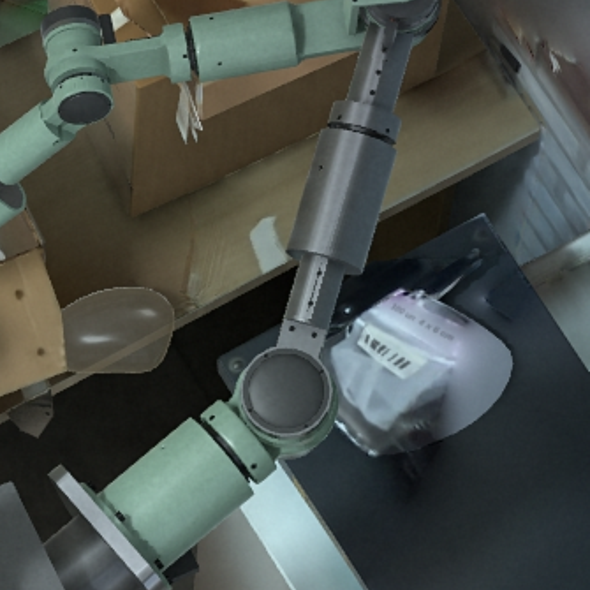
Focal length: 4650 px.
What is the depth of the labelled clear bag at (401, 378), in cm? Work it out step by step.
Real size ≈ 17.5 cm
Opposite edges: (341, 427), (474, 322)
Apparent size = √((474 - 341)² + (427 - 322)²) = 169 px
Distance from the camera = focal length · real size / apparent size = 4650 · 17.5 / 169 = 481.5 cm
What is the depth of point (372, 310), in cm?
474.8
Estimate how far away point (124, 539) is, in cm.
423.2
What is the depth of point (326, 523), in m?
4.694
